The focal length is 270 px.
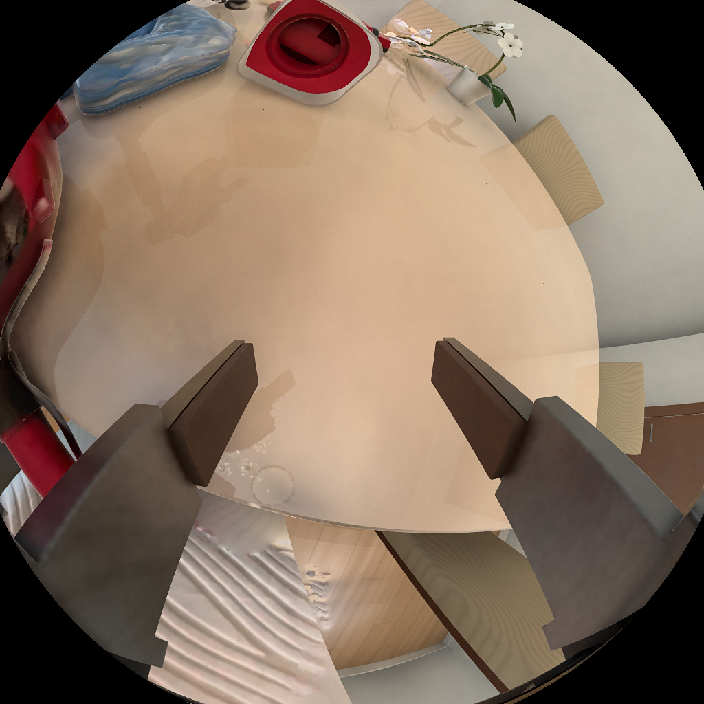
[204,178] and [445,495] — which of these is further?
[445,495]

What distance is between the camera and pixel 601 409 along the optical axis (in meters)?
0.728

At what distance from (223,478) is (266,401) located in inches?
2.10

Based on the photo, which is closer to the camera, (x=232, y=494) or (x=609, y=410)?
(x=232, y=494)

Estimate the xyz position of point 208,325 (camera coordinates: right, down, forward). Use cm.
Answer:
(-8.1, -1.5, 13.6)

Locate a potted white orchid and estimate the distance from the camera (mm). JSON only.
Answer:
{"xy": [469, 93], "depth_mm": 359}

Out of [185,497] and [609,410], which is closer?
[185,497]

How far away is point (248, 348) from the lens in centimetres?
7.7

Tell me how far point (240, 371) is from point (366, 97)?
371 millimetres

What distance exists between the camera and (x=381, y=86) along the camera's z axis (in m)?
0.253

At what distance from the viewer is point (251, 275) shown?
0.150 metres

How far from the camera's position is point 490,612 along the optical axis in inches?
7.76

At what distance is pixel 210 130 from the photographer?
0.139m

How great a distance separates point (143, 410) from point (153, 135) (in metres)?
0.228

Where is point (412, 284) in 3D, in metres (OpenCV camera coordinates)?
(0.050, -0.055, 0.212)

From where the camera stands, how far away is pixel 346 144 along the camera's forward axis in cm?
20.0

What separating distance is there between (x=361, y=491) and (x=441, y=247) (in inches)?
8.98

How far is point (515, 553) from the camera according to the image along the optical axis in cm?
42.8
